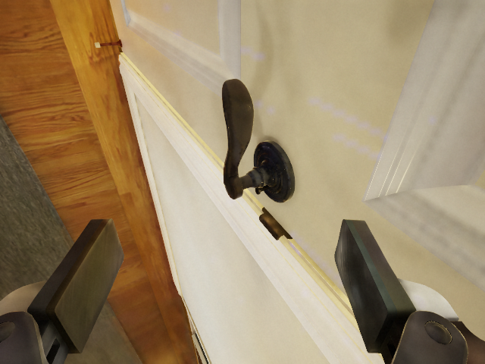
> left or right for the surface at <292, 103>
right
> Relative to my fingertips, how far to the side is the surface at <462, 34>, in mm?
102 right
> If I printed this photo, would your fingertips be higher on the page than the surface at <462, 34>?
no
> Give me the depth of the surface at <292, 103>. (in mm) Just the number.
226
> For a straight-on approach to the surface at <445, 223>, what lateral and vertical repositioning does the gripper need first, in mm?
120 right; 26 down
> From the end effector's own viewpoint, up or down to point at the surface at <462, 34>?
up
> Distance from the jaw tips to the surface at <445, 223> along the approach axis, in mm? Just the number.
28
